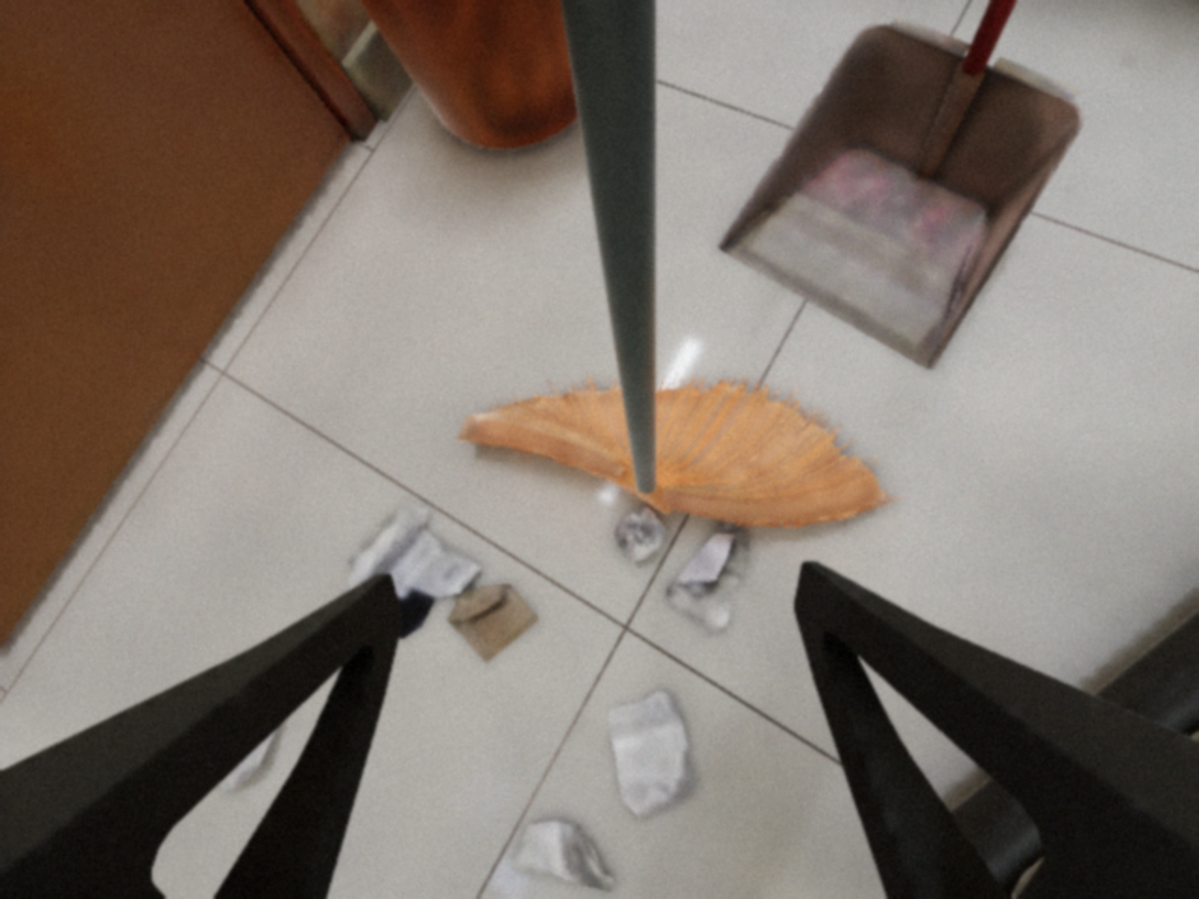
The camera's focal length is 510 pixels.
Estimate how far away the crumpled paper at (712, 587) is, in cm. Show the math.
Actual size ~ 9.6 cm
Edge pixels: (689, 616), (749, 543)
Apparent size = sqrt((749 - 689)**2 + (616 - 543)**2) = 94 px
Depth = focal length * actual size / apparent size = 510 * 9.6 / 94 = 52.1 cm
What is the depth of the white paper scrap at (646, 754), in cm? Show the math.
Actual size ~ 7.1 cm
Edge pixels: (616, 762), (687, 745)
Apparent size = sqrt((687 - 616)**2 + (762 - 745)**2) = 73 px
Depth = focal length * actual size / apparent size = 510 * 7.1 / 73 = 49.6 cm
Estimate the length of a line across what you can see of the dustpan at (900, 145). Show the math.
Actual size ~ 22.7 cm
Edge pixels: (817, 93), (1024, 222)
Apparent size = sqrt((1024 - 817)**2 + (222 - 93)**2) = 244 px
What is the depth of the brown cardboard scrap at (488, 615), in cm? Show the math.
Actual size ~ 7.5 cm
Edge pixels: (463, 637), (516, 591)
Apparent size = sqrt((516 - 463)**2 + (637 - 591)**2) = 70 px
Depth = focal length * actual size / apparent size = 510 * 7.5 / 70 = 54.6 cm
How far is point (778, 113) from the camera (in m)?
0.620
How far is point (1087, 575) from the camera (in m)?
0.477
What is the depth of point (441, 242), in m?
0.653
